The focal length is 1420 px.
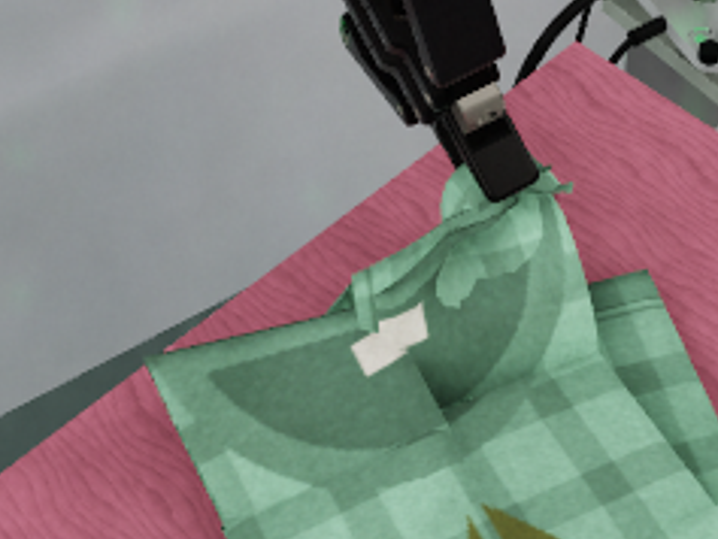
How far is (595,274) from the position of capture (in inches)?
22.28

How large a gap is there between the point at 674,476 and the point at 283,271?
18.2cm

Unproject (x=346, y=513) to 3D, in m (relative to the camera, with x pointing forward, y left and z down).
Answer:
(0.481, 0.004, 0.082)

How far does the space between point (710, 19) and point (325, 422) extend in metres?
0.518

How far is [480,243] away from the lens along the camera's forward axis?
1.698 ft

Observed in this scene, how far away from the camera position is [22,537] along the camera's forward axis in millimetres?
515

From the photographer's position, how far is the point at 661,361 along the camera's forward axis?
20.77 inches

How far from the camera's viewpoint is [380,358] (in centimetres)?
50.1

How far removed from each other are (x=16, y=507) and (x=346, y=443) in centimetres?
12.5

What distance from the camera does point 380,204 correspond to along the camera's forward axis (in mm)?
597

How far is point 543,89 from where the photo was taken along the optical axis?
0.631 m

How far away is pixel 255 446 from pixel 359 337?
5.2cm

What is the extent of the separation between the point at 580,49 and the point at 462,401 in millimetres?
207

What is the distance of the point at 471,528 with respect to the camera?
47.2 cm

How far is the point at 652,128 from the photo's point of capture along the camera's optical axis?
611 mm

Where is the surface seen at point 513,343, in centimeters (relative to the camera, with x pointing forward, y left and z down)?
(51.7, -5.7, 2.7)

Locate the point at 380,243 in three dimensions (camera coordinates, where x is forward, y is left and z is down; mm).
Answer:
(584, -9, -11)

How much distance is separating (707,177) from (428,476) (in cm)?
19.7
